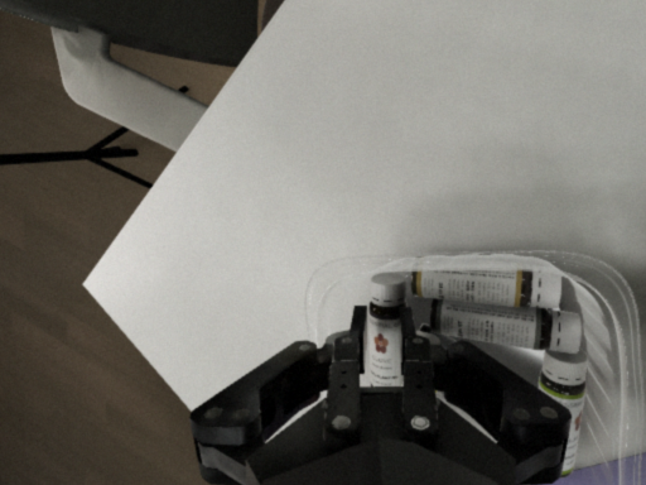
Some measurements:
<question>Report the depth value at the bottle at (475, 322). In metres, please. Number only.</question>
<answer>0.191</answer>
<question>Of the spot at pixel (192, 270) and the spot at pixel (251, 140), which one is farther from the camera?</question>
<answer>spot at pixel (192, 270)</answer>
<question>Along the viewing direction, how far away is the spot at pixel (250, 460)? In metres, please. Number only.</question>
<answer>0.119</answer>
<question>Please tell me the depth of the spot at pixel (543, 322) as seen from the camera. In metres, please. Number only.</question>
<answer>0.175</answer>
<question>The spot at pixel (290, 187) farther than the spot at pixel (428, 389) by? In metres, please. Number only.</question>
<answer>0.122</answer>
